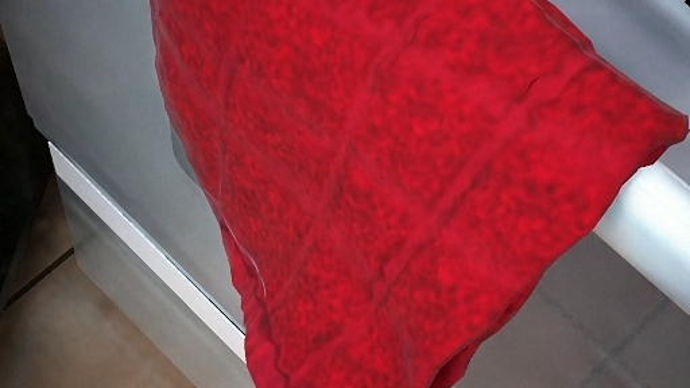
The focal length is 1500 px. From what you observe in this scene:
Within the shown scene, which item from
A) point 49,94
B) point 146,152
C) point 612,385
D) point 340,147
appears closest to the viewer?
point 340,147

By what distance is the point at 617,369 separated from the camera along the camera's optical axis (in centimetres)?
50.9

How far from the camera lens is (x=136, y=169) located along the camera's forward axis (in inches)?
32.08

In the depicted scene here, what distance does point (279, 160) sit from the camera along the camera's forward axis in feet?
1.15

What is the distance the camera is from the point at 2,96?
1.10 metres

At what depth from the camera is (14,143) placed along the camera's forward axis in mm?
1088

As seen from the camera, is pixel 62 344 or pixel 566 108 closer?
pixel 566 108

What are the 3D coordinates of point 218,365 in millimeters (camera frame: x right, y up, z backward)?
(-85, -116, -1011)

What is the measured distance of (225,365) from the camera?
1.00 m

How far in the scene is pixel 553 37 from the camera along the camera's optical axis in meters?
0.30

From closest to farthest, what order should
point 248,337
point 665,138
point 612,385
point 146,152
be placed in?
point 665,138 < point 248,337 < point 612,385 < point 146,152

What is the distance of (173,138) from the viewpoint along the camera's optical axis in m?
0.72

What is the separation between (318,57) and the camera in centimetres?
32.4

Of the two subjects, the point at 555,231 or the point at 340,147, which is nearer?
the point at 555,231

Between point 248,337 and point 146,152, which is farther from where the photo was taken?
point 146,152

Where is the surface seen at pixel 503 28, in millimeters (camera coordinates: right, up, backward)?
(32, 33, -303)

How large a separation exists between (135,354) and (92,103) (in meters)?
0.41

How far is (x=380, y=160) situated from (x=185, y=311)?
677 mm

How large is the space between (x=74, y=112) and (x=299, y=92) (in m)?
0.52

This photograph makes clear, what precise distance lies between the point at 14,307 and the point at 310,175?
87.6cm

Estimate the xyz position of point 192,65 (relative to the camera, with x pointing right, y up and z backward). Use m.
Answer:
(-0.037, 0.031, -0.359)

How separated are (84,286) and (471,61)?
0.92m

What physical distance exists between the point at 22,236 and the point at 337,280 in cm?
75.5
